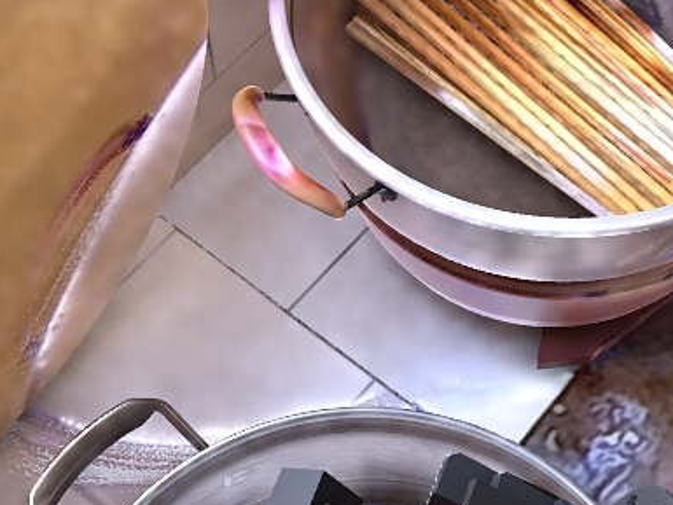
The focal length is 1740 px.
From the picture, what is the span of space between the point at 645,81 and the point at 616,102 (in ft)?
0.089

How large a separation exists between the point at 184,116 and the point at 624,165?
0.756 feet

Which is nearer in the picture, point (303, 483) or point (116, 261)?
point (303, 483)

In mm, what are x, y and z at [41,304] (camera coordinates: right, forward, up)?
(-154, 912, -27)

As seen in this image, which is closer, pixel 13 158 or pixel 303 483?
pixel 303 483

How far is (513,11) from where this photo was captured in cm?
93.8

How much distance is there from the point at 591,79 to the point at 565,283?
110mm

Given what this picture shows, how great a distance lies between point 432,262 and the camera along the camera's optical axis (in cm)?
90.1

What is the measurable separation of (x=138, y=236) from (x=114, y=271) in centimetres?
2.3

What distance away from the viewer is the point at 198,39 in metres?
0.879

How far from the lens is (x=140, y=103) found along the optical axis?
2.863 feet

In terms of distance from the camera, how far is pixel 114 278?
957mm

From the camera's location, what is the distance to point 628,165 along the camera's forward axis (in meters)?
0.884

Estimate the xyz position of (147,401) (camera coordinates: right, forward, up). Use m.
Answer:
(-0.094, 0.869, -0.074)

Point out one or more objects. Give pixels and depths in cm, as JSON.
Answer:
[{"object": "chopstick", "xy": [476, 34], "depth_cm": 93.1}]

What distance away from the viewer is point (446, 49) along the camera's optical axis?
3.041 feet

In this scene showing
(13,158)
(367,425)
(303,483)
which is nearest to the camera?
(303,483)

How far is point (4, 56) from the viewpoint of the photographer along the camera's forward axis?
0.762 m
